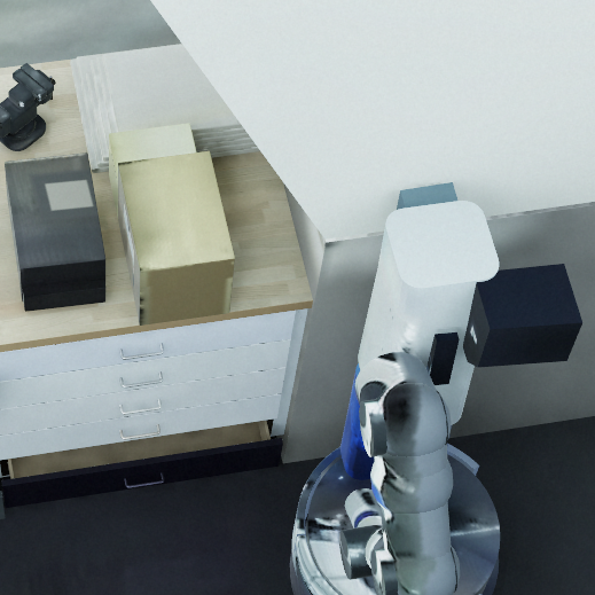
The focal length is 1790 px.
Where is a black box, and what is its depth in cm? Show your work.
Location: (44, 201)
Edge pixels: (46, 157), (67, 306)
Size in pixels = √((67 − 46)² + (306 − 157)²) = 150 px
True size ≈ 36.5 cm
Distance from the camera = focal length × true size ÷ size in pixels = 1790 × 36.5 ÷ 150 = 435.6 cm
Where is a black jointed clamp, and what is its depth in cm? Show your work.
Location: (12, 126)
Edge pixels: (3, 144), (46, 74)
Size in pixels = √((46 − 3)² + (144 − 74)²) = 82 px
True size ≈ 20.4 cm
Distance from the camera = focal length × true size ÷ size in pixels = 1790 × 20.4 ÷ 82 = 445.3 cm
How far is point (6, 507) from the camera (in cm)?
487.5
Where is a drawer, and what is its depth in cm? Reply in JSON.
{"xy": [181, 368], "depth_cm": 451.6}
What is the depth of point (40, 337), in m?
4.253
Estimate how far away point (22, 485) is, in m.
4.773
